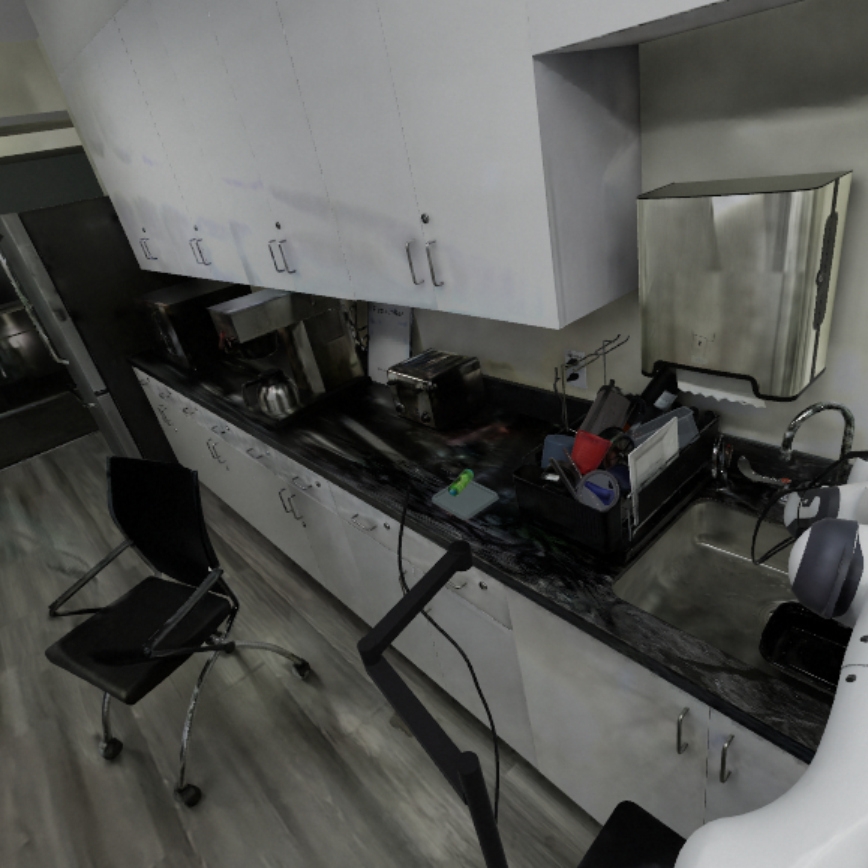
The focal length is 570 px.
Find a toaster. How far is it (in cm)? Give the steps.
Location: (417, 389)
Endpoints: (395, 408), (481, 368)
Span in the image = sqrt((481 - 395)^2 + (408 - 368)^2) = 95 px
Actual span ≈ 32.5 cm
Depth = focal length * actual span / span in the image = 570 * 32.5 / 95 = 195.0 cm
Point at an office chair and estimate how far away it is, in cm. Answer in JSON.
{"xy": [161, 498], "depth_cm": 187.4}
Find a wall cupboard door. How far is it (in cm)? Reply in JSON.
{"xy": [267, 128], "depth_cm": 168.4}
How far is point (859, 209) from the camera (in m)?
1.00
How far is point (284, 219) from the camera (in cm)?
185.8
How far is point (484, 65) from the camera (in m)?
1.05
